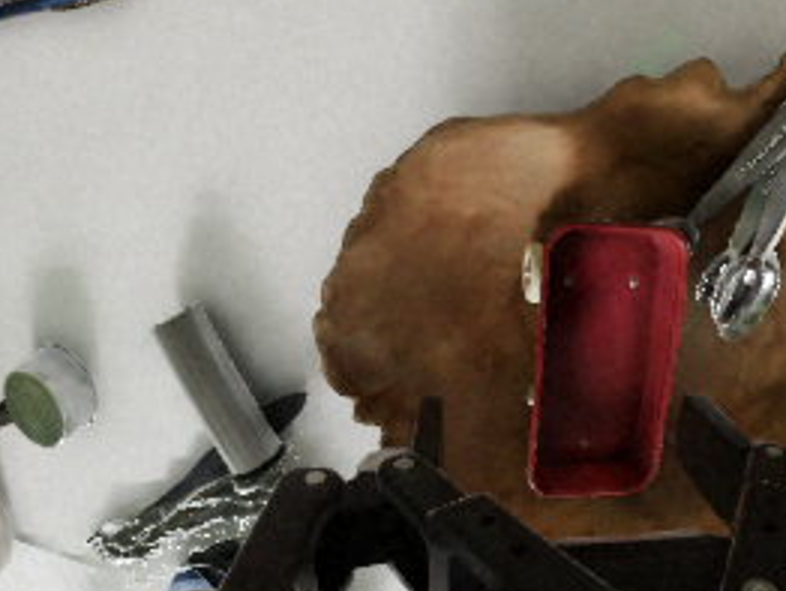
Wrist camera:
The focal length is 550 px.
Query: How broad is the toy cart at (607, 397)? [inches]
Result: 2.0 inches
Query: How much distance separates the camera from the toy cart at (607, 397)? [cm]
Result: 20.5 centimeters
